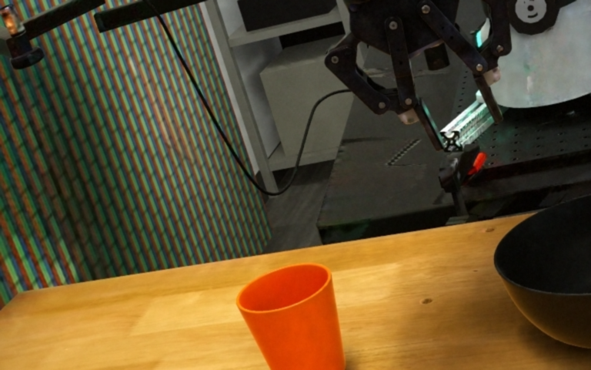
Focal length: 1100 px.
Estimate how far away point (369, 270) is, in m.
1.04
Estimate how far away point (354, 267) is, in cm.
105.8
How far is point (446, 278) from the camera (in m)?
0.98
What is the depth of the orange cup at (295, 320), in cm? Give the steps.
True size: about 7.0 cm
Endpoints: (249, 328), (337, 314)
Size in pixels = sqrt((337 - 249)^2 + (328 - 314)^2) = 89 px
Depth = focal length * true size / size in pixels = 1100 * 7.0 / 89 = 86.5 cm
